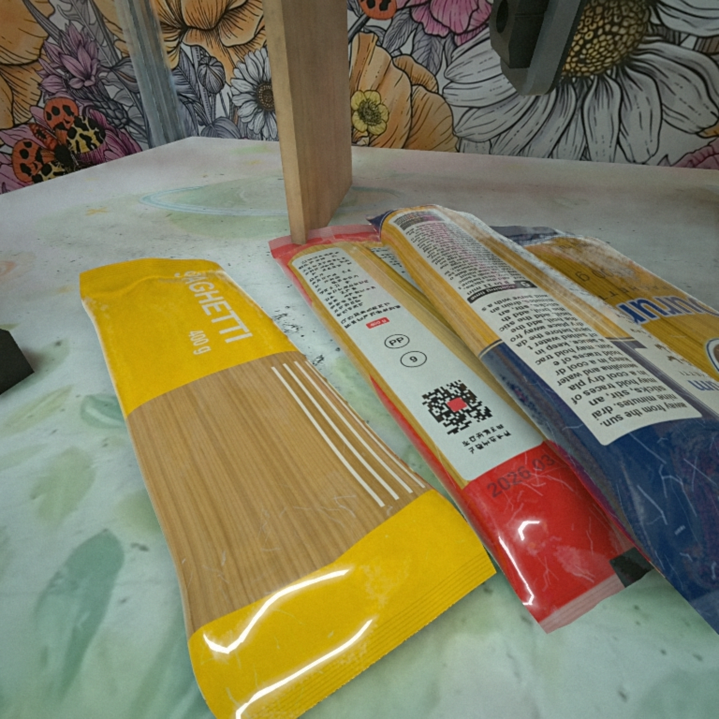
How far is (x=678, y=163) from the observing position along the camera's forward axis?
0.532 metres

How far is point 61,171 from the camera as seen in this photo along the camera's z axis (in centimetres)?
60.7

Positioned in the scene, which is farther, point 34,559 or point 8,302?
point 8,302

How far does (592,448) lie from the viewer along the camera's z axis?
126 millimetres

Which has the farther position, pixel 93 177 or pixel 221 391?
pixel 93 177

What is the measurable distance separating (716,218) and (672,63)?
23.6cm

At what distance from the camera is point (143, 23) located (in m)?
0.640

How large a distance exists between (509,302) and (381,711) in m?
0.145

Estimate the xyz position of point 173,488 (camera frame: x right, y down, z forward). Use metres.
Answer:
(-0.064, 0.044, 0.149)

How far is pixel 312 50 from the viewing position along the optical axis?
29.8 centimetres

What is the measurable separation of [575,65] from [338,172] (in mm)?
342

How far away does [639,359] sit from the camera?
0.151 m

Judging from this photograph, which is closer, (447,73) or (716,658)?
(716,658)

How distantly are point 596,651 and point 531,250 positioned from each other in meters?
0.210

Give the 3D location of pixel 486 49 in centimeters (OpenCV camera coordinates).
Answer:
(15.7, -38.4, 53.7)

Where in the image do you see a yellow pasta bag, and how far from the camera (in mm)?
[281, 531], 132 mm

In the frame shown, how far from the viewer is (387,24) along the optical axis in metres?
0.560

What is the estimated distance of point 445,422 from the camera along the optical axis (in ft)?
0.552
